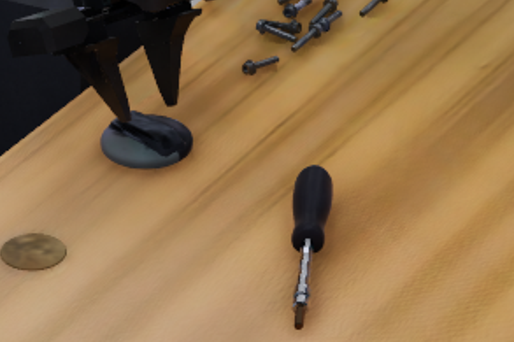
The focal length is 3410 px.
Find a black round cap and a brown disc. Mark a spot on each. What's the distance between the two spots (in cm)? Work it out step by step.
Black round cap: at (160, 149), depth ≈ 267.9 cm
Brown disc: at (27, 258), depth ≈ 257.7 cm
Gap in the image plane ≈ 13.4 cm
Depth gap = 267.9 − 257.7 = 10.2 cm
Straight-line distance = √(gap in the image plane² + depth gap²) = √(13.4² + 10.2²) = 16.8 cm
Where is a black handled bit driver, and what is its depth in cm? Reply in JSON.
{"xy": [313, 179], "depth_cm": 261.1}
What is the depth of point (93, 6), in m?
2.656
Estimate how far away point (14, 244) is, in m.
2.593
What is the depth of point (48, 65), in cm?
293.8
